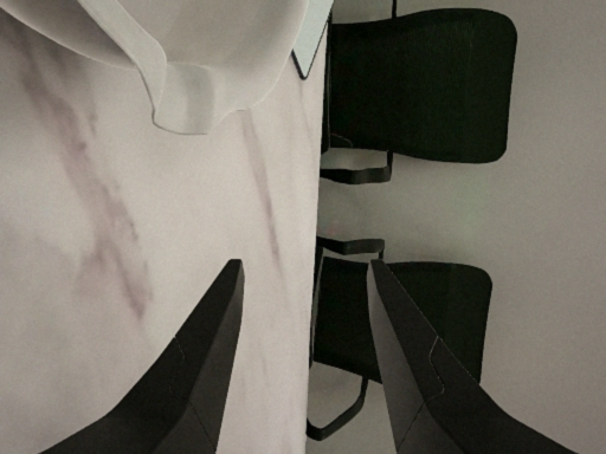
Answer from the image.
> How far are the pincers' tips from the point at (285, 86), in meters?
0.446 meters.
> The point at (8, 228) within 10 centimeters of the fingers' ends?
No
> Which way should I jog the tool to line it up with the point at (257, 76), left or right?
Pretty sure it's left.
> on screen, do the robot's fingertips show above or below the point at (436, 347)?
The robot's fingertips appear above the point at (436, 347) in the picture.
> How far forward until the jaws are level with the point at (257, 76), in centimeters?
Around 12.2 centimeters forward.
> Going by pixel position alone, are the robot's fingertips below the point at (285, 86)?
Yes.
